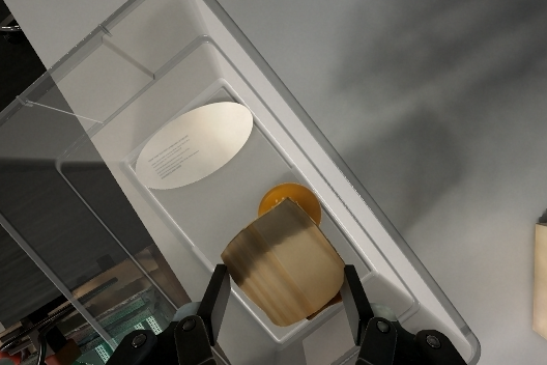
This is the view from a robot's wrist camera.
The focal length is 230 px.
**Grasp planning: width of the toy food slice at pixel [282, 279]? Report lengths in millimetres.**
About 61 millimetres

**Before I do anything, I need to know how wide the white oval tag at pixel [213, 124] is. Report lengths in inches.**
About 2.8 inches

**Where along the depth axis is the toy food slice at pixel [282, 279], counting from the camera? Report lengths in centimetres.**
About 14.0 centimetres

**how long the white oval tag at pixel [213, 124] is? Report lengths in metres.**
About 0.145 metres

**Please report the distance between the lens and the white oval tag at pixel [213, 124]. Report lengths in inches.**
About 9.9 inches

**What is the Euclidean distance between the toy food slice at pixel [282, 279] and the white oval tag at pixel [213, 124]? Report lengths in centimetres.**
About 18.0 centimetres

